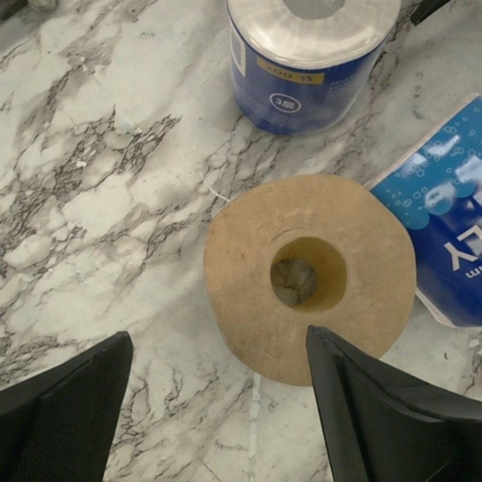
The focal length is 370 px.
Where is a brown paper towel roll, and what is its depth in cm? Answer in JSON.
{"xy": [370, 310], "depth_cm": 19.1}
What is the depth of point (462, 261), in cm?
21.0
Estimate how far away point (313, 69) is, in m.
0.215
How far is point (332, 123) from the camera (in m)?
0.299
